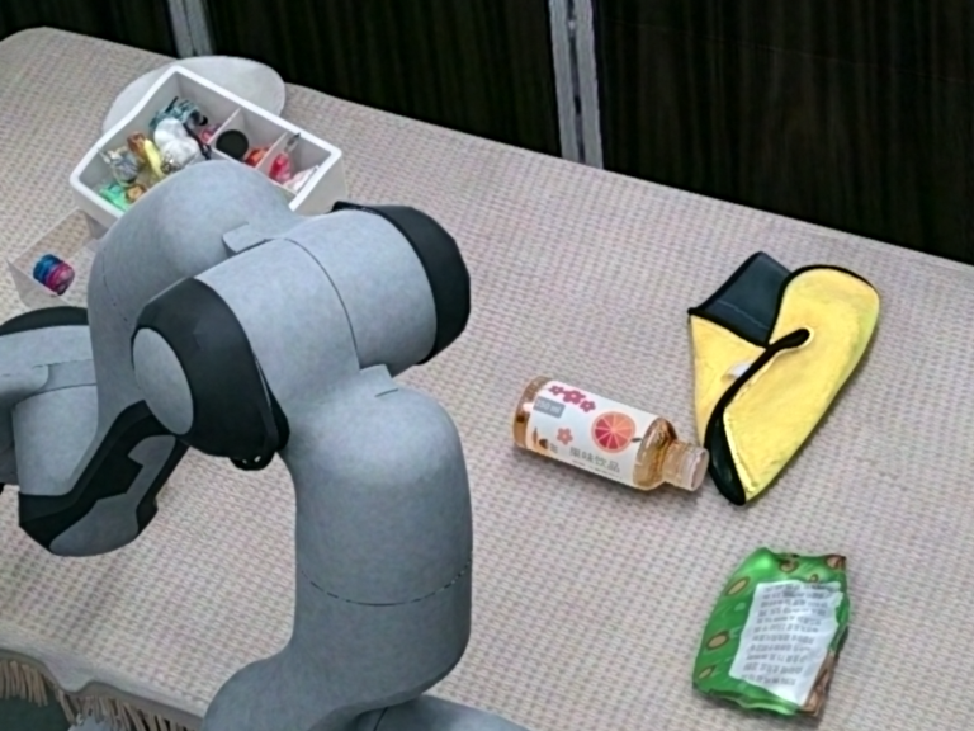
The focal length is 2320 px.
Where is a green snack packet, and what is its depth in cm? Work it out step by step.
Position in the image: (799, 633)
Edge pixels: (715, 606), (836, 645)
Size in the image = √((836 - 715)² + (645 - 606)²) = 127 px
Actual size ≈ 11.1 cm
Depth = focal length × actual size / size in the image = 2320 × 11.1 / 127 = 202.8 cm
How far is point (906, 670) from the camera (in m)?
1.978
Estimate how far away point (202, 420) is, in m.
1.357
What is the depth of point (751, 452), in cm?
209.9
